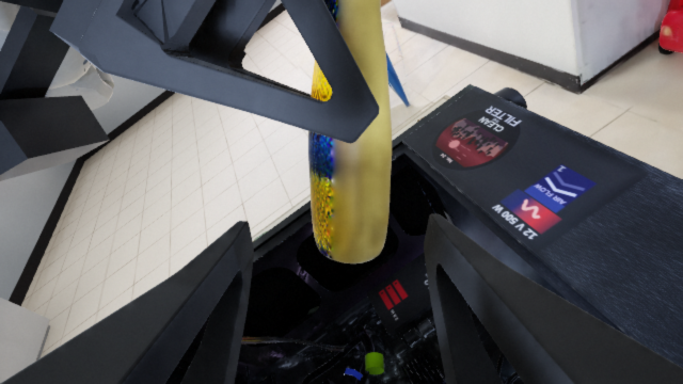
Point <283, 260> lies at roughly 41.8 cm from the camera.
The distance separating point <339, 298> from the fingertips is 39.0 cm.
The along-axis distance from the fingertips to point <570, 297> works out to 5.2 cm.
